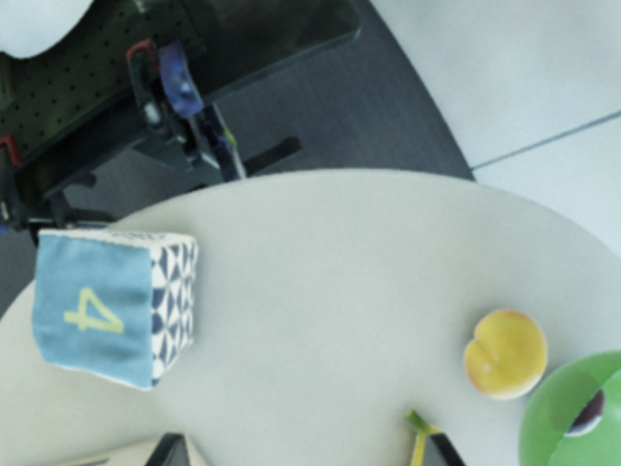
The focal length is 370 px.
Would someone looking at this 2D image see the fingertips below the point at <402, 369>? Yes.
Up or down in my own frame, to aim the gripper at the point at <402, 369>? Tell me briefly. Go down.
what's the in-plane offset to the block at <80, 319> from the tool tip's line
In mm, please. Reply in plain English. 118 millimetres to the left and 31 millimetres up, then it's aligned.
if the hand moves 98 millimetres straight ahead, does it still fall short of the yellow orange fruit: No
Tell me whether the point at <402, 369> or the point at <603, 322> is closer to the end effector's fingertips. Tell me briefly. The point at <402, 369> — that one's closer.
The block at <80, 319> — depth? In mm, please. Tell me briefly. I'd estimate 167 millimetres.
